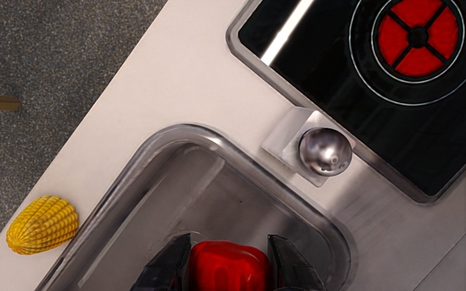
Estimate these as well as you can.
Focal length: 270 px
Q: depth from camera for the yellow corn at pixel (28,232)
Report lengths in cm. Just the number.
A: 17.7
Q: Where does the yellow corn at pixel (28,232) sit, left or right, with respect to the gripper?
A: left
